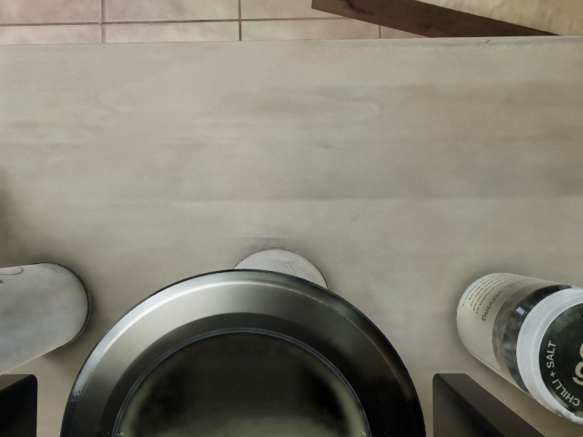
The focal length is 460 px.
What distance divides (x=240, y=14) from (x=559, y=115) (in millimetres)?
1088

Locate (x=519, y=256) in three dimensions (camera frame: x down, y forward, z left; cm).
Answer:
(2.3, 27.2, -13.4)

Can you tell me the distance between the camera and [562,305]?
0.609 ft

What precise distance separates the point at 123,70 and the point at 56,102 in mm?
44

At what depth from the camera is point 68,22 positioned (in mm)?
1210

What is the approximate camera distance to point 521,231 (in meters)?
0.273

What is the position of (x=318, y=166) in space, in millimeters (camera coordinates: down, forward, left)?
(-31, 274, -16)

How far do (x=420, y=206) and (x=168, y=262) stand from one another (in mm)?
152

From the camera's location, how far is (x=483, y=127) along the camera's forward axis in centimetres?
27.5

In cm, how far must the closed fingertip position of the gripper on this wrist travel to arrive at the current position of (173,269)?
16.8

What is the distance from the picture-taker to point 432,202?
273 mm

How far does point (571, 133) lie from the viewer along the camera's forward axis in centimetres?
27.5

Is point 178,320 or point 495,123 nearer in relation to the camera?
point 178,320

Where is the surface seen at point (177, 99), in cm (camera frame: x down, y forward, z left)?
(-7.0, 27.5, 6.8)

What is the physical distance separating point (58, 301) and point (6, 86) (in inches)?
5.37

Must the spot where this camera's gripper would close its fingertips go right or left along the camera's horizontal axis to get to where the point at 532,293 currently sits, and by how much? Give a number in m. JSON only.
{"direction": "right", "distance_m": 0.120}

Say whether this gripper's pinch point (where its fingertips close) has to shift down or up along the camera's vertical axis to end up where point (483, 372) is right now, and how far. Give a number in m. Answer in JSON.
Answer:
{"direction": "down", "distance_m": 0.045}

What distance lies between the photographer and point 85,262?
0.272 meters

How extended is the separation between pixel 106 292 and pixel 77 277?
1.9 centimetres

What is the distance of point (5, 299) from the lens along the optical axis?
19.7 cm

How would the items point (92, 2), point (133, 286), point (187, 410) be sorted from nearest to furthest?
1. point (187, 410)
2. point (133, 286)
3. point (92, 2)

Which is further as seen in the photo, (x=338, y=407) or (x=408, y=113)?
(x=408, y=113)

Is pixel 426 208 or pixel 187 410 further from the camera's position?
pixel 426 208

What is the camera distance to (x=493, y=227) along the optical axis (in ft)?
0.895

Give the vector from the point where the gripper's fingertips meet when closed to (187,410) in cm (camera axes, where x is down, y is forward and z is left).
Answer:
(-1.1, -3.3, 0.6)

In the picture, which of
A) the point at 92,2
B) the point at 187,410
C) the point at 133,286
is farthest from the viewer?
the point at 92,2

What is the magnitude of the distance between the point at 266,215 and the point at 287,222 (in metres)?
0.013
